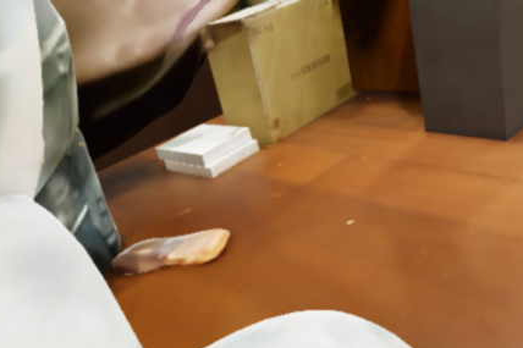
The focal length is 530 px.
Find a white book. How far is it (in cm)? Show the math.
Position in the image: (216, 142)
Opposite edges: (172, 161), (240, 127)
Size in pixels = √((240 - 172)² + (161 - 127)²) = 76 px
Real size ≈ 14.4 cm
Distance = focal length · real size / size in pixels = 530 · 14.4 / 76 = 100.4 cm
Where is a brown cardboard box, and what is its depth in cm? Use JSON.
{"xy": [254, 77], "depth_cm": 95.8}
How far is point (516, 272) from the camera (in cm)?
51.9
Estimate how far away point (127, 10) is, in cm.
93.9
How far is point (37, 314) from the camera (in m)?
0.336
